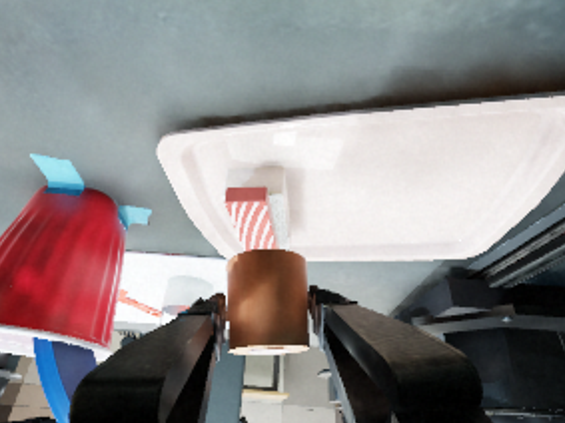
| fingertip-to-toy sushi topping at pixel (252, 214) displacement | 0.6 centimetres left / 2.0 centimetres up / 5.1 centimetres forward. |
| the flat tray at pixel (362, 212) sideways correction | 7.4 centimetres right. |
| L/R offset from the jaws to the red plastic cup at pixel (48, 270) | 12.7 centimetres left. |
| gripper advance to level with the red plastic cup at pixel (48, 270) | 4.4 centimetres. |
| the flat tray vert. offset from the gripper's centerline, wrist cam | 0.5 centimetres up. |
